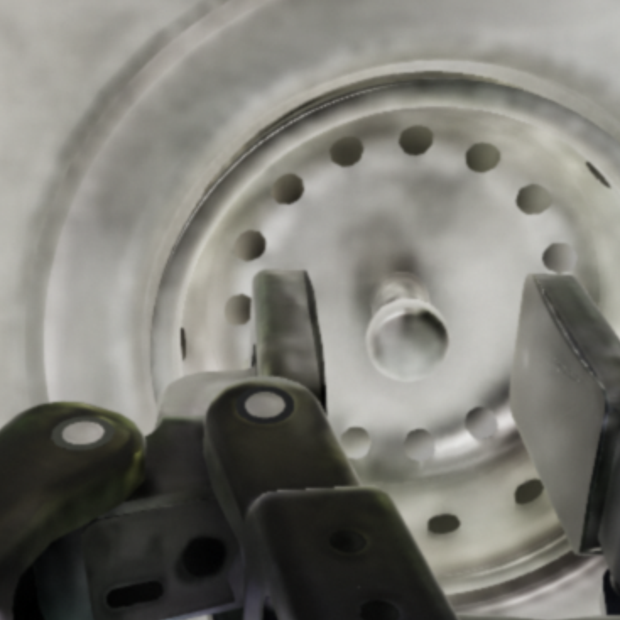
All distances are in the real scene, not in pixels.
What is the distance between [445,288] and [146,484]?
0.10 metres

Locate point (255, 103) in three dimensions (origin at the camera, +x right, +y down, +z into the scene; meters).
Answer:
(-0.007, -0.028, 0.168)

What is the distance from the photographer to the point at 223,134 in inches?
6.67

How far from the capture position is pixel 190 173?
0.17m

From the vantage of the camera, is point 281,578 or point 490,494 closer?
point 281,578

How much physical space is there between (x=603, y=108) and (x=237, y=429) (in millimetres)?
82

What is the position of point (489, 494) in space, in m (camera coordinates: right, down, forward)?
(0.030, 0.031, 0.213)

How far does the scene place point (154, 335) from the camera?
18.0cm

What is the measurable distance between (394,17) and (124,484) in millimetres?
79

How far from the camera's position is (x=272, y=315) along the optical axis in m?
0.15

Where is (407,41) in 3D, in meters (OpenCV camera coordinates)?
(0.013, -0.036, 0.167)

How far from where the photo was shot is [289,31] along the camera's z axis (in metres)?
0.17

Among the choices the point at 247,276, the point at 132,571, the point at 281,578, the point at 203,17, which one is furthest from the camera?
the point at 247,276

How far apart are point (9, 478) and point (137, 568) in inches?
0.69

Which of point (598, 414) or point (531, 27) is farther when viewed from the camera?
point (531, 27)

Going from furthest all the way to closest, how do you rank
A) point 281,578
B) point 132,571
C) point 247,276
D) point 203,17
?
point 247,276 > point 203,17 > point 132,571 > point 281,578

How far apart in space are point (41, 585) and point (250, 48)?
0.254ft

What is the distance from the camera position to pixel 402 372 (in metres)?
0.19

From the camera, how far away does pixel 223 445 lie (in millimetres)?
119

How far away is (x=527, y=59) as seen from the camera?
0.556 feet

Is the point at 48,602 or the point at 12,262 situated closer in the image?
the point at 48,602

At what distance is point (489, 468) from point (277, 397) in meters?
0.10

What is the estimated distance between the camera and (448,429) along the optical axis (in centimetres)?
21.8
